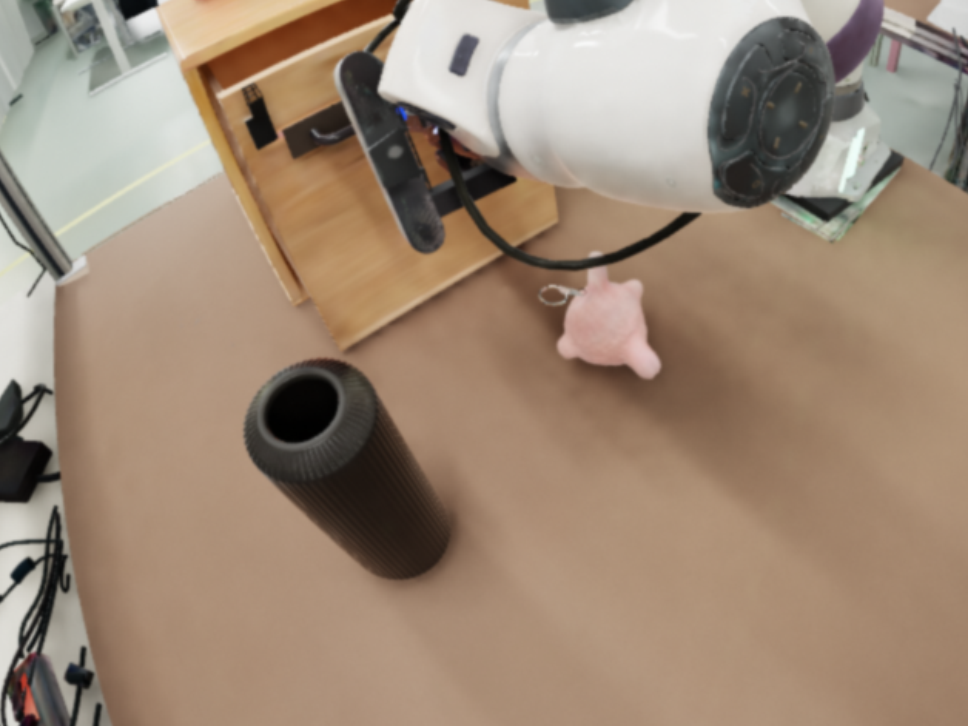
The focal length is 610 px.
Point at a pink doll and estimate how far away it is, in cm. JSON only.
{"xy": [608, 332], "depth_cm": 54.5}
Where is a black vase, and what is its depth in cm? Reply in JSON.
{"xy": [333, 447], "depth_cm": 33.2}
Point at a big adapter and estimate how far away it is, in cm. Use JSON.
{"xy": [0, 469], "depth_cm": 53.0}
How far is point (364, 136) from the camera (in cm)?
30.6
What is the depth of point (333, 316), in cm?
60.7
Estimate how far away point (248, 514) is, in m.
0.518
